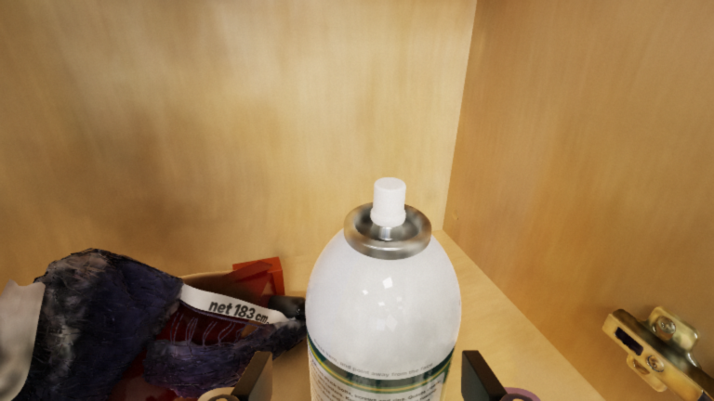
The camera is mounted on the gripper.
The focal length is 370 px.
pointing at pixel 247,290: required horizontal and vertical move
8.9cm left, 0.2cm up.
What's the remaining forward stroke to pixel 247,290?
10.7cm.
Check whether pixel 311,112 lies right of the TCP. (yes/no)
No.
Is pixel 667,148 left or right of the robot hand?
Right.
Pixel 667,148 — how far ahead of the fingertips along the approach axis?
3.1cm.
